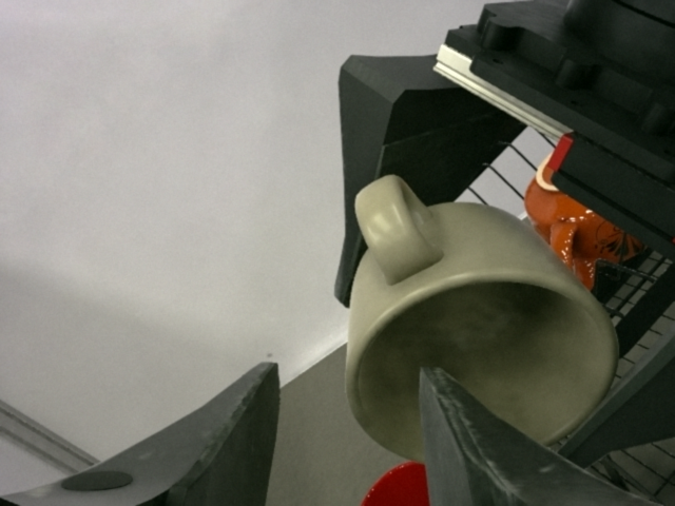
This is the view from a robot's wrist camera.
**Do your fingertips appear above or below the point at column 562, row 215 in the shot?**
below

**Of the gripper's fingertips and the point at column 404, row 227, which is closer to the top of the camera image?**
the point at column 404, row 227

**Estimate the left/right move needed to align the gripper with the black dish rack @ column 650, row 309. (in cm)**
right 14.2

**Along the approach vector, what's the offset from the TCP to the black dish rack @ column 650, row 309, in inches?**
3.9

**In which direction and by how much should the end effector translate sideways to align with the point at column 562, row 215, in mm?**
right 129

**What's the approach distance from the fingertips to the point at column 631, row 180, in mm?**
10

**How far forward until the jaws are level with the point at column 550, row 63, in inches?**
1.7

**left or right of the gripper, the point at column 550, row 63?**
right

